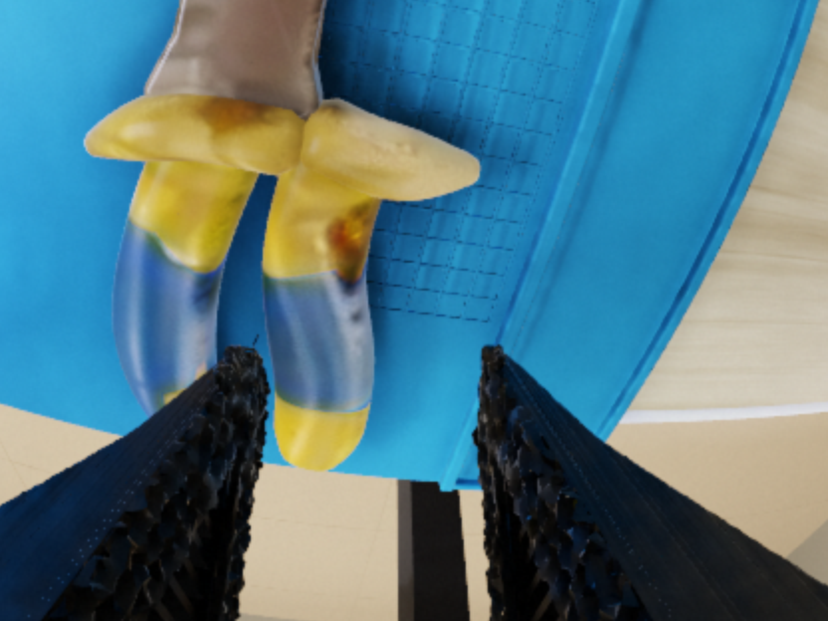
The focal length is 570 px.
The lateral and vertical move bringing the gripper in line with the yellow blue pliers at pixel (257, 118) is 0.020 meters left and 0.042 meters up.
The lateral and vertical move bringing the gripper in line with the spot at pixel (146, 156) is 0.042 meters left and 0.036 meters up.
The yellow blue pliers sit 0.096 meters from the camera.
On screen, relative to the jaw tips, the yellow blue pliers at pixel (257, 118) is higher.
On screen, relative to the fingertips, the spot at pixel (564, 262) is higher.
